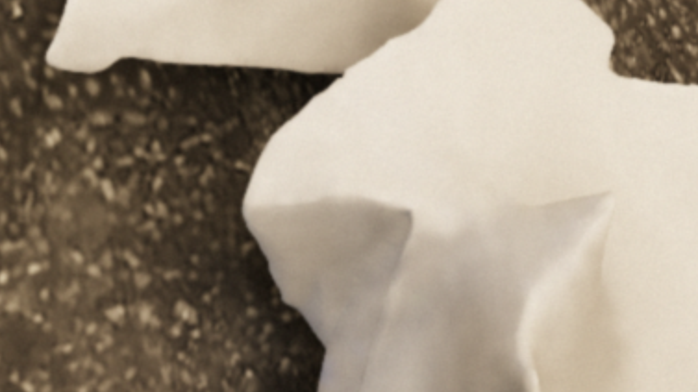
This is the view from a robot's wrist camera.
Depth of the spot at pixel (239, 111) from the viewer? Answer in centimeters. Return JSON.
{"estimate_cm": 25.8}
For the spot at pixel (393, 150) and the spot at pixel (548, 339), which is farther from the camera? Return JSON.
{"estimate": "spot at pixel (393, 150)"}
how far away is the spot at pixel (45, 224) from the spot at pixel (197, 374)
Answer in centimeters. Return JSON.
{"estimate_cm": 4.2}
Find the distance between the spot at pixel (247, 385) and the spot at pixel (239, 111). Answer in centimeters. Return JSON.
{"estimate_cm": 5.2}
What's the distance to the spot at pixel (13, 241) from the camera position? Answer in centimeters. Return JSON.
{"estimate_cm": 22.4}
